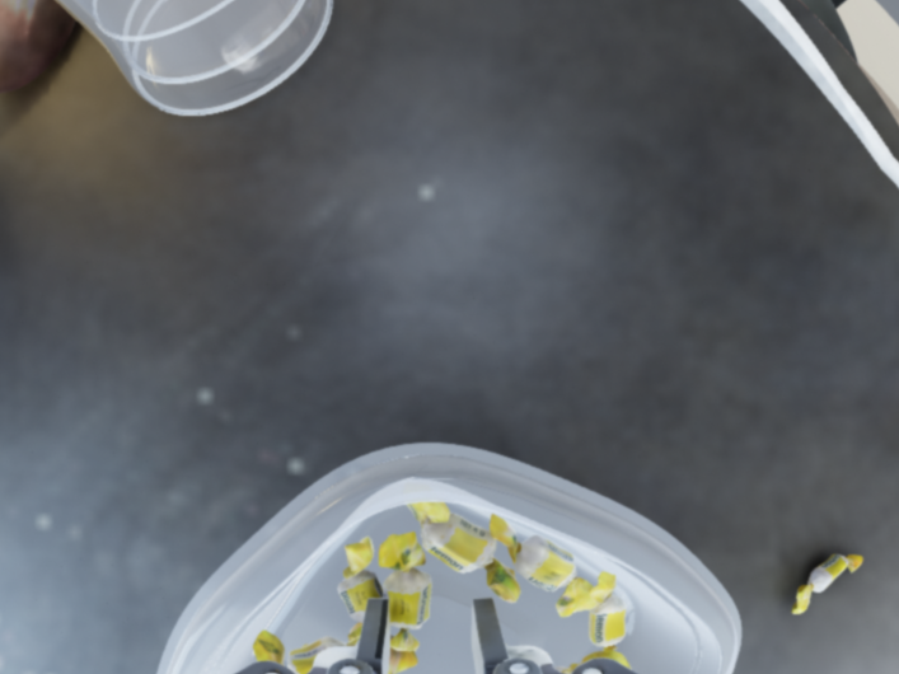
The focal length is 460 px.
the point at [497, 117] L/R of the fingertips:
Right
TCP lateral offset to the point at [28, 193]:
19.5 centimeters to the left
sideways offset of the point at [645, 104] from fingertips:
8.9 centimeters to the right
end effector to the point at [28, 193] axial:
1.6 centimeters
